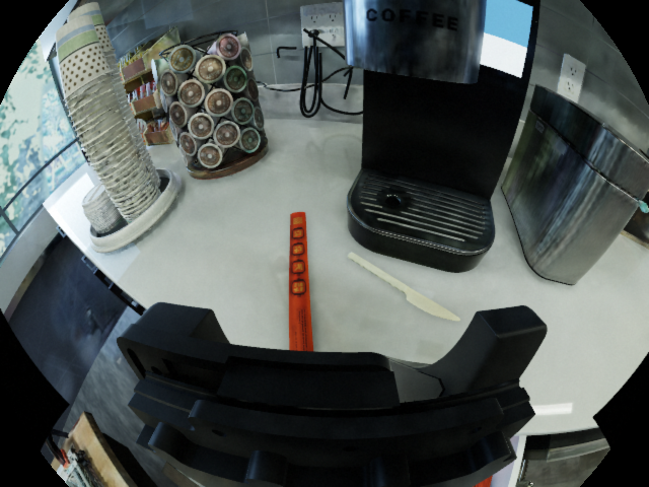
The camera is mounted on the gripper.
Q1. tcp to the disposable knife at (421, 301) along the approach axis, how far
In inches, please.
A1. About 3.8 in, forward only.

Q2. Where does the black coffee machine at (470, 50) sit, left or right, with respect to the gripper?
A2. Right!

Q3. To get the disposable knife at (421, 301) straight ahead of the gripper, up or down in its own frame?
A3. Go down.

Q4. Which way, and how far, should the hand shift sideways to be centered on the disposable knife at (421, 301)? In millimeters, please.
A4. Best guess: 91 mm to the right.

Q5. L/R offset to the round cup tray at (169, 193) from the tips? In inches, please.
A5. It's 12.0 in to the left.

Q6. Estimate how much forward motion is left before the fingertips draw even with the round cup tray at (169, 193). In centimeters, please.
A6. Roughly 26.2 cm ahead of the tips.

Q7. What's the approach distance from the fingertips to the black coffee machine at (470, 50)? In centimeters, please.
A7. About 5.6 cm.

